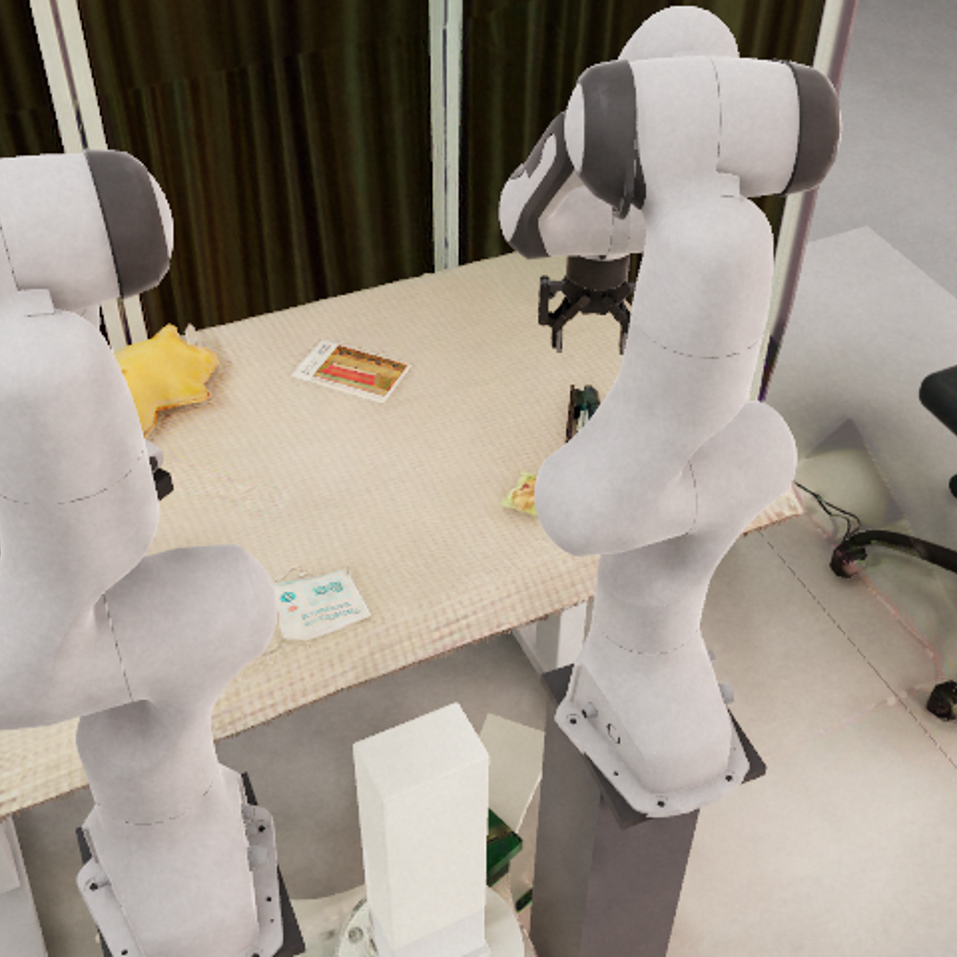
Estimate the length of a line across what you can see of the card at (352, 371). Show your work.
Physical size ≈ 14.1 cm
Edge pixels: (305, 359), (398, 384)
Size in the image = √((398 − 305)² + (384 − 359)²) = 96 px
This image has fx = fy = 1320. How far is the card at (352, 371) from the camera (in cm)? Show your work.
Distance from the camera = focal length × physical size ÷ size in the image = 1320 × 14.1 ÷ 96 = 193.9 cm
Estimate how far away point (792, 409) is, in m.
2.886
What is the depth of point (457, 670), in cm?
232.5
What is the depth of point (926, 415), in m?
2.897
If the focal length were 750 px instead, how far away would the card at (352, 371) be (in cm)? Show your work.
Distance from the camera = focal length × physical size ÷ size in the image = 750 × 14.1 ÷ 96 = 110.2 cm
